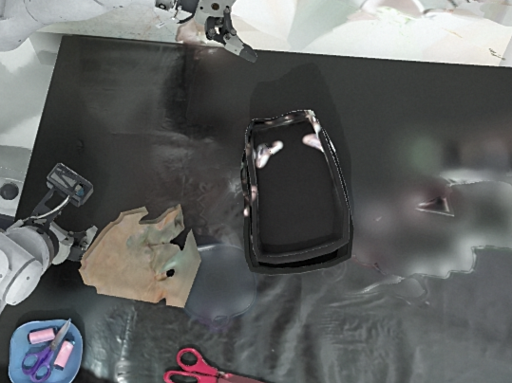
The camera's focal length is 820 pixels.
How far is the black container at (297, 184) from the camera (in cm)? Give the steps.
Actual size ≈ 27.5 cm
Edges: (290, 112), (301, 272)
Size in the image = √((301 − 290)² + (272 − 112)²) = 160 px
Distance = focal length × actual size ÷ size in the image = 820 × 27.5 ÷ 160 = 140.9 cm
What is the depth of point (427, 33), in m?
1.47
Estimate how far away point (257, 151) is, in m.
1.46
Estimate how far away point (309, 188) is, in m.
1.39
